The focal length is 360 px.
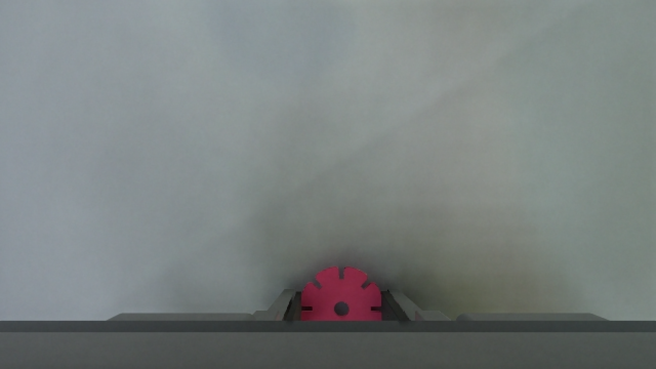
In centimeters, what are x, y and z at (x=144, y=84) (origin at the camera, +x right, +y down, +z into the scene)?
(-7.6, -4.1, 15.0)

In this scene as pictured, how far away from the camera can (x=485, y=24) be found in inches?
5.96

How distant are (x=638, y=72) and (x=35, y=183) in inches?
9.89

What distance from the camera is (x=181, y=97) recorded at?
0.150 m

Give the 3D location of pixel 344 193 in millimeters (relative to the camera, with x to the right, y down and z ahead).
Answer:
(7, 4, 148)

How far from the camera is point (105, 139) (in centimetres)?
14.9

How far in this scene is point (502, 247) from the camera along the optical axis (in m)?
0.146

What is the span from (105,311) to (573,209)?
0.192 m

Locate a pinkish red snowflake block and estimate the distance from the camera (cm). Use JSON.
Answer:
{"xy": [367, 297], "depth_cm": 14.0}

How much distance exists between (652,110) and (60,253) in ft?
0.812

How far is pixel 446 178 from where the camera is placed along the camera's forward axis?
0.148 meters

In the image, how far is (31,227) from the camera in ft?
0.482

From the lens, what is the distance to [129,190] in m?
0.148

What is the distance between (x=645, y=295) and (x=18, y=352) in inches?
7.62

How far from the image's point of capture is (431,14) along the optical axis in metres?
0.152
